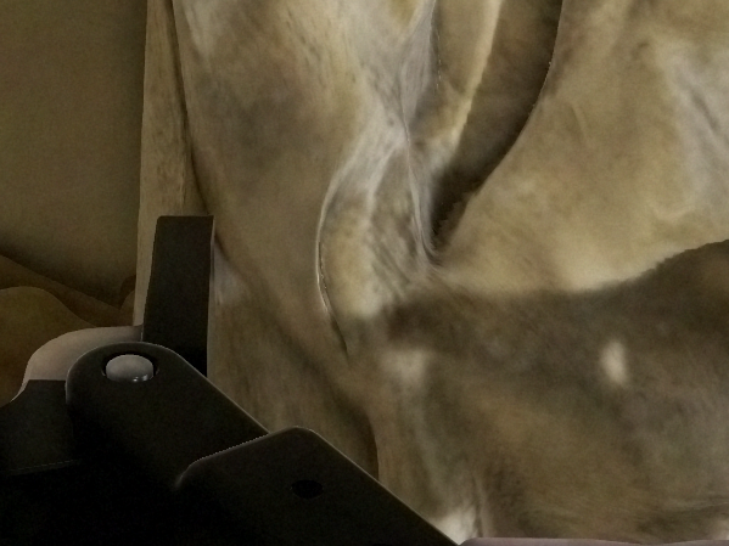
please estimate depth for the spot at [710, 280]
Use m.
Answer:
I'd estimate 0.175 m.
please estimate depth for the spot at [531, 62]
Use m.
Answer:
I'd estimate 0.201 m.
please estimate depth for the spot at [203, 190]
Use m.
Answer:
I'd estimate 0.201 m.
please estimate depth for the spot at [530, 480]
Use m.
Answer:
I'd estimate 0.193 m.
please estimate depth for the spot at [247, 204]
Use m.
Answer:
I'd estimate 0.187 m.
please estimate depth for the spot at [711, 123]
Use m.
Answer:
I'd estimate 0.171 m.
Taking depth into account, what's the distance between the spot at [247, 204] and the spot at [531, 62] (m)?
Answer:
0.052 m or so.
